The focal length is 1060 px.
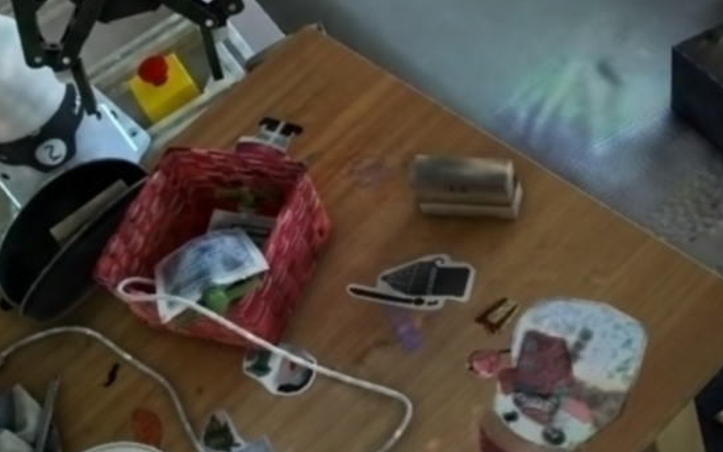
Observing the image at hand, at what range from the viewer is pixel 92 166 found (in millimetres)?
908

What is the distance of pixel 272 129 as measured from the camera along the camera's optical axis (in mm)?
936

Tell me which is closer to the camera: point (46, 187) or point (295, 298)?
point (295, 298)

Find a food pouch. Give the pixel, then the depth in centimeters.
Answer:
[222, 262], 73.8 centimeters

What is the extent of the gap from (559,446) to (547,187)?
0.21 metres

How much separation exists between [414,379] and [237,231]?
0.17 meters

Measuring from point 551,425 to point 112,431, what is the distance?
1.084 feet

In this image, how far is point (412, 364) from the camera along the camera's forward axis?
2.492 ft

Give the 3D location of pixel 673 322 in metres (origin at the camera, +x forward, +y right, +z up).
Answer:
(0.722, 0.210, -0.065)

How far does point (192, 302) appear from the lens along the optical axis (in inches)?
27.18

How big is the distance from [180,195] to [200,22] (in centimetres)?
17.9

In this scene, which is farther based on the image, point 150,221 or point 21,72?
point 21,72

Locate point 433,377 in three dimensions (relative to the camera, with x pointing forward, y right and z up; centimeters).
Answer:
(74.9, 5.0, -10.7)

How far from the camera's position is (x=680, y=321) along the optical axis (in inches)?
28.38

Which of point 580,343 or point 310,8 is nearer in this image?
point 580,343

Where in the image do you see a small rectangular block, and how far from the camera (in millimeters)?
[494,171], 781 millimeters

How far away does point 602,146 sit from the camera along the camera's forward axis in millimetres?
1556

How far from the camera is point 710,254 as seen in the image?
1403 millimetres

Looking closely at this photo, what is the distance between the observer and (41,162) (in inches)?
44.26
